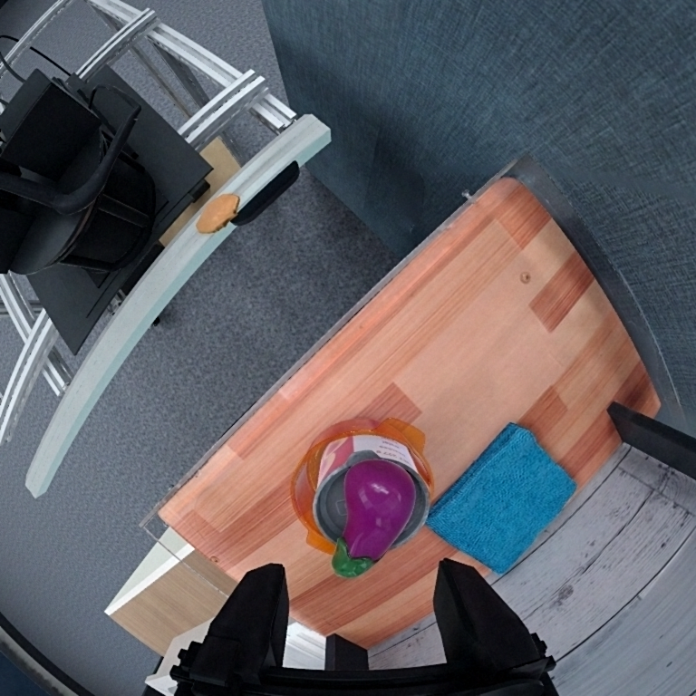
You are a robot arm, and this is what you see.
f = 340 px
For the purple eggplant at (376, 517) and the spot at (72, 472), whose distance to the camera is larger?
spot at (72, 472)
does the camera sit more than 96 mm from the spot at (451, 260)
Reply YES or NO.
YES
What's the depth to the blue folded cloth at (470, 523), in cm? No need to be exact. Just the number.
23
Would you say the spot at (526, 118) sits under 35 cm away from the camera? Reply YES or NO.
YES
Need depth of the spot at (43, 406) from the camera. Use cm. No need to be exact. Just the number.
83
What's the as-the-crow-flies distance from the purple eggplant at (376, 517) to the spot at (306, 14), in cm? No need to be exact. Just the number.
43
